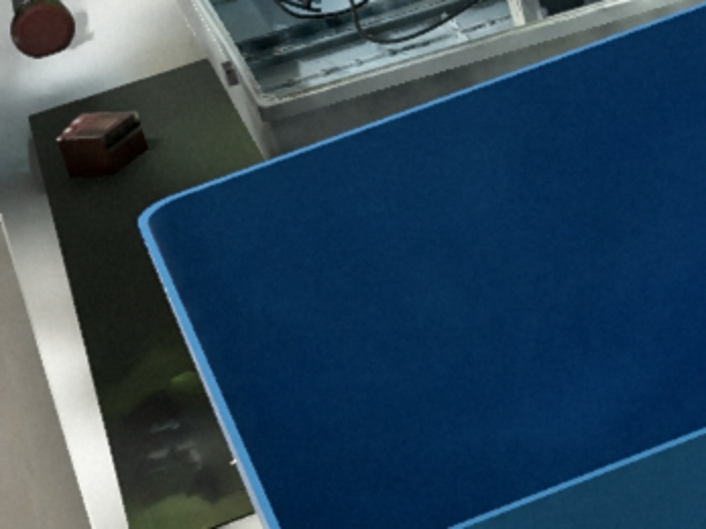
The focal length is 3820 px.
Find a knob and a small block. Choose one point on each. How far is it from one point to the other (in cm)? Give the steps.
Knob: at (47, 27), depth ≈ 229.2 cm
Small block: at (102, 149), depth ≈ 210.2 cm
Difference in the image plane ≈ 8.5 cm
Depth difference = 229.2 − 210.2 = 19.0 cm
Distance = √(difference in the image plane² + depth difference²) = √(8.5² + 19.0²) = 20.8 cm
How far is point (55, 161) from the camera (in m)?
2.15
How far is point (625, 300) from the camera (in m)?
1.50
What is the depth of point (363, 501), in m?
1.48
